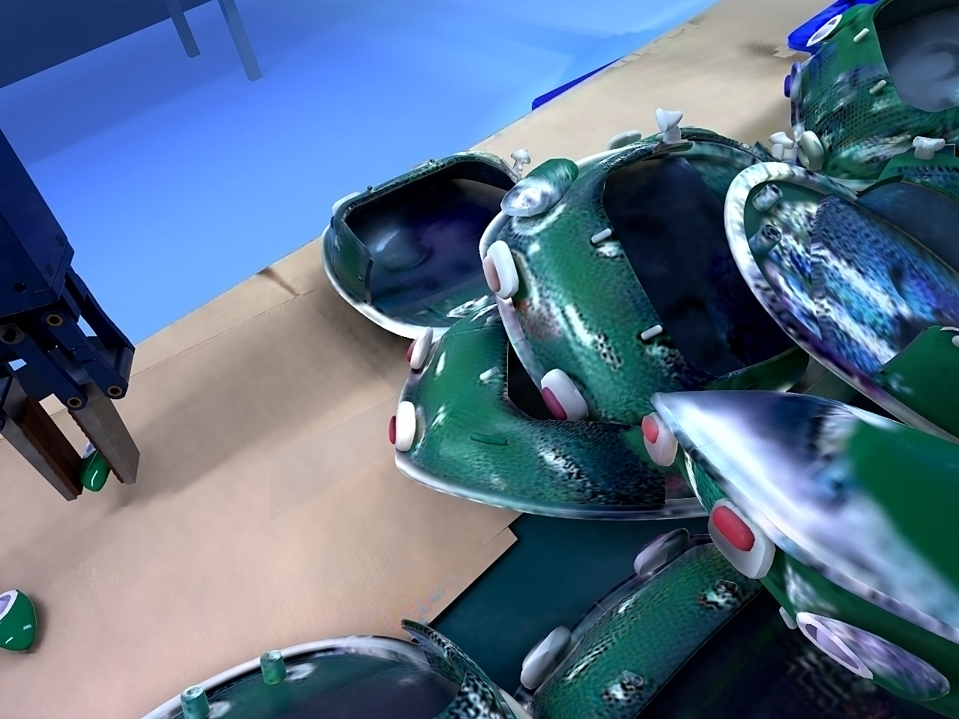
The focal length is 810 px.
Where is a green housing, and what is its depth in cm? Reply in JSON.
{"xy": [843, 525], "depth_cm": 20.7}
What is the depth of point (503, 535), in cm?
36.8
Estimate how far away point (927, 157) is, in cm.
39.9
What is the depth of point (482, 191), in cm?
55.0
